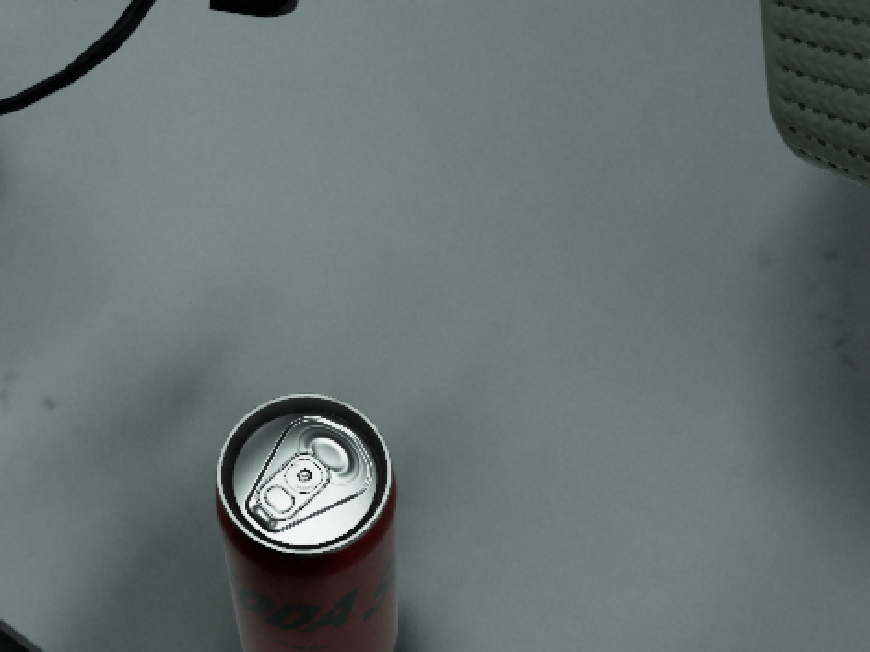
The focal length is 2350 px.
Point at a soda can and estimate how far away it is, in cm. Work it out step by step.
Pixel: (308, 584)
Edge pixels: (219, 528), (397, 528)
Apparent size = 397 - 219 = 178 px
True size ~ 5.5 cm
Distance = focal length * true size / apparent size = 2350 * 5.5 / 178 = 72.6 cm
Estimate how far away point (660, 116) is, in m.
0.939
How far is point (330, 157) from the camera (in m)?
0.937
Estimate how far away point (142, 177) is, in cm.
93.7
